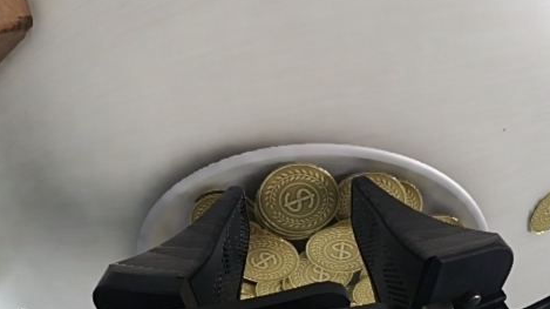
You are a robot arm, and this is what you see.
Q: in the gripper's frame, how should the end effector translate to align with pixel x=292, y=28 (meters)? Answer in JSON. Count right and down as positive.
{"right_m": -0.002, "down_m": -0.067}
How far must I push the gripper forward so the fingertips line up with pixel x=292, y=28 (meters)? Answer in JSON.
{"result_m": 0.013}
